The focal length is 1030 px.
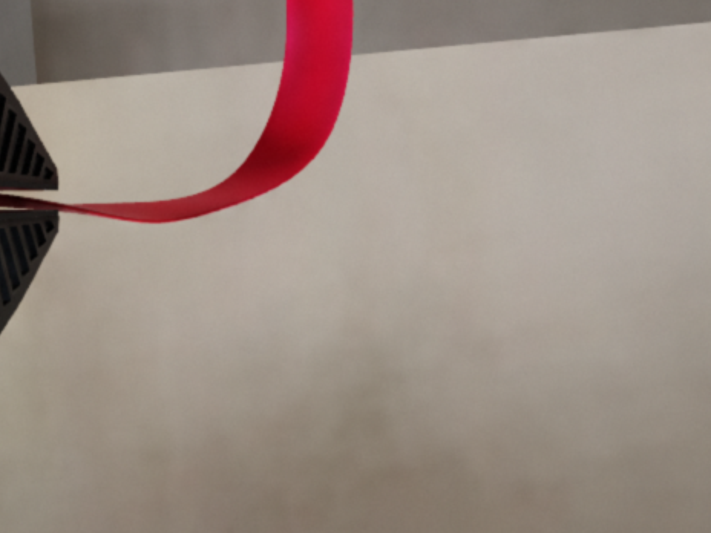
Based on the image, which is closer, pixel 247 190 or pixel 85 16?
pixel 247 190

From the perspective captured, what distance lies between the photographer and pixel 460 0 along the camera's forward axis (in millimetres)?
676

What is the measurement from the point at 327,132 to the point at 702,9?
0.481 meters

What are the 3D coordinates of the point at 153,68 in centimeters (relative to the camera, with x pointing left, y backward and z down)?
(13.4, -68.4, -13.2)

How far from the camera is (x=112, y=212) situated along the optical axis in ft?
0.731

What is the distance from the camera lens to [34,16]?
0.686 meters

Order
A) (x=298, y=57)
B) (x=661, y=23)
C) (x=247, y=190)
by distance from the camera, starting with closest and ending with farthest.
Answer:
(x=247, y=190) → (x=298, y=57) → (x=661, y=23)

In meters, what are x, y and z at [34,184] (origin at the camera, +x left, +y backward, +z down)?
(0.060, -0.193, -0.015)

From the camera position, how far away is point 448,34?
2.220ft

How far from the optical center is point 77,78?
685 millimetres

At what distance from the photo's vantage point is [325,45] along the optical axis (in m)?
0.277

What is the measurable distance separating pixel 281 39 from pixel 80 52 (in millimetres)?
134

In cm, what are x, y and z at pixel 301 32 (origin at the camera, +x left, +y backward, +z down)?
(1.5, -27.9, -6.3)

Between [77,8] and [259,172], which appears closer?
[259,172]

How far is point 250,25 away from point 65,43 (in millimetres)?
124

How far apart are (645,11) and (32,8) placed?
0.405 metres

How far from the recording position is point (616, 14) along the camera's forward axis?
0.673 meters

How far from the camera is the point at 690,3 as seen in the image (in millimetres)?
671

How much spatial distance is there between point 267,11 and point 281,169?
0.442m

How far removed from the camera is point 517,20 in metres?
0.675

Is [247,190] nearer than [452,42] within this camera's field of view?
Yes

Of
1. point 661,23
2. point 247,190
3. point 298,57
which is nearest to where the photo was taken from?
point 247,190

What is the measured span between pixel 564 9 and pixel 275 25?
19.0 centimetres
